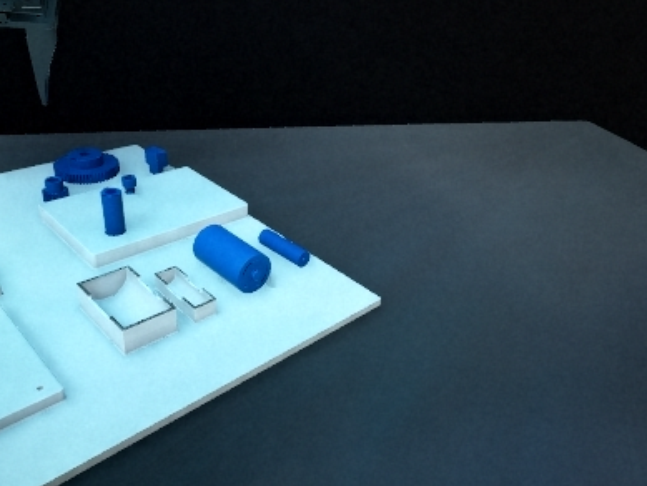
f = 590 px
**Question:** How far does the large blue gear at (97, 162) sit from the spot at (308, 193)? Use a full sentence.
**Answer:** The direct distance between the spot at (308, 193) and the large blue gear at (97, 162) works out to 216 millimeters.

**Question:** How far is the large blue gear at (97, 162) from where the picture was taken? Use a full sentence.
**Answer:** The picture puts the large blue gear at (97, 162) at a depth of 600 millimeters.

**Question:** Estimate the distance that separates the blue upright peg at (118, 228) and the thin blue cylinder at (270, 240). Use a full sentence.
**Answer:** The distance from the blue upright peg at (118, 228) to the thin blue cylinder at (270, 240) is 123 millimeters.

